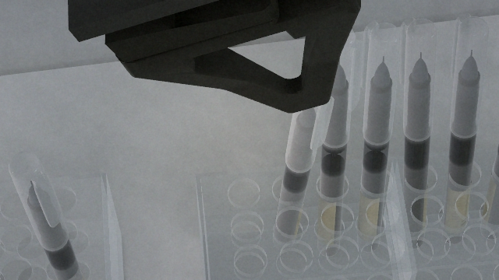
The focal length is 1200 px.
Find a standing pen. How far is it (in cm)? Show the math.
Location: (307, 131)
Opposite edges: (287, 144), (316, 150)
Span in the image = √((316 − 287)² + (150 − 144)²) = 30 px
True span ≈ 1.1 cm
Depth = focal length × true span ÷ span in the image = 1200 × 1.1 ÷ 30 = 44.0 cm
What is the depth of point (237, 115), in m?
0.557
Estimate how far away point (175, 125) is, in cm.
55.5
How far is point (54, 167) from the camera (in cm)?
54.5
